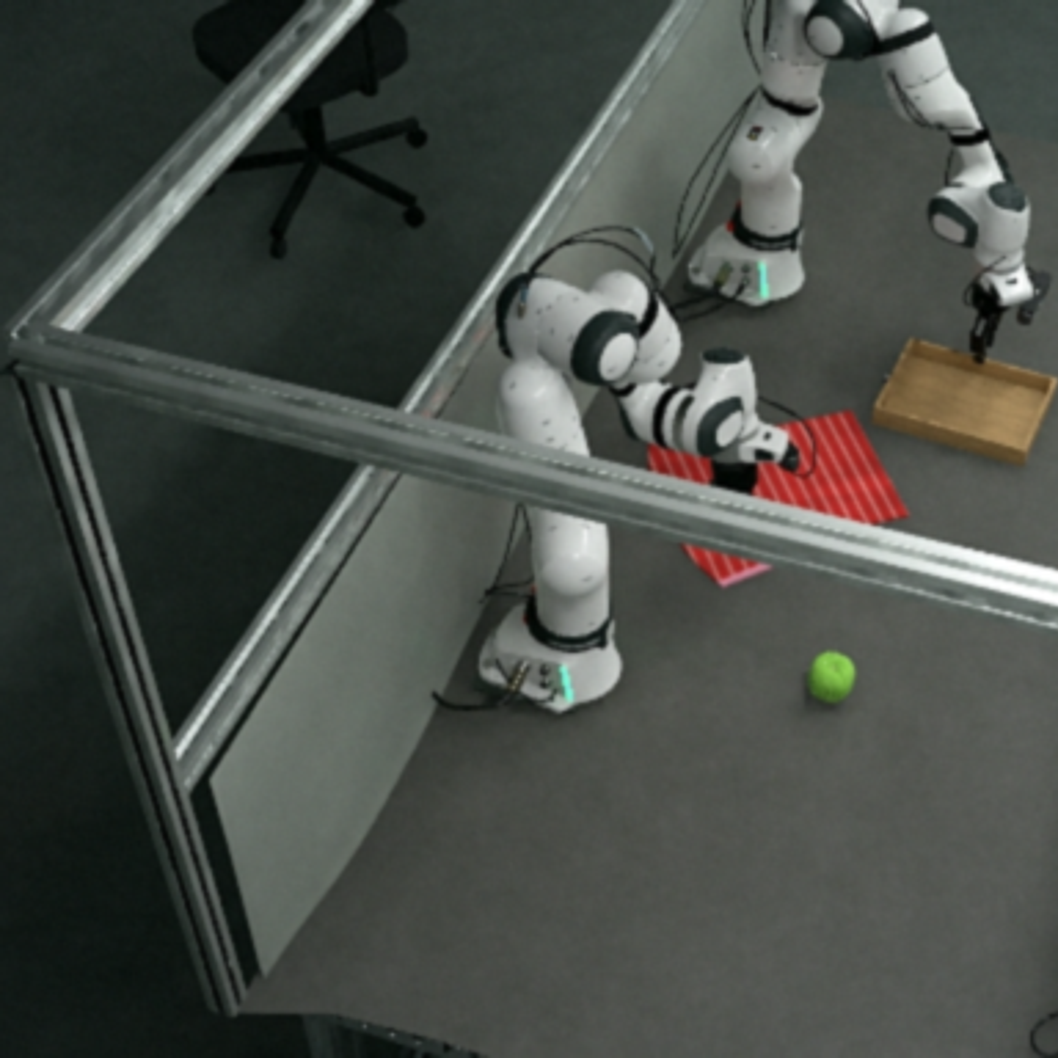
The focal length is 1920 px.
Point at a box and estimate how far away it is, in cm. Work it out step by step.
Pixel: (927, 409)
Endpoints: (884, 377), (1041, 423)
Apparent span = √((1041 − 884)² + (423 − 377)²) = 164 px
Physical span ≈ 29.8 cm
Depth = focal length × physical span ÷ apparent span = 1920 × 29.8 ÷ 164 = 348.9 cm
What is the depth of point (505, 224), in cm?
510.0
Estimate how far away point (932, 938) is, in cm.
273.6
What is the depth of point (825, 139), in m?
4.11
